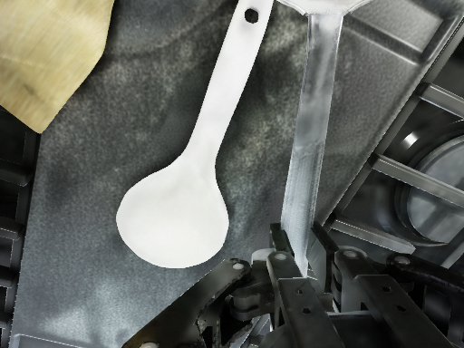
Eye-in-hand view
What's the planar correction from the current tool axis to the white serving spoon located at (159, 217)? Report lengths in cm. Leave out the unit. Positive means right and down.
(-9, 1)
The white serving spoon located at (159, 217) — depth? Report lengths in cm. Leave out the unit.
23
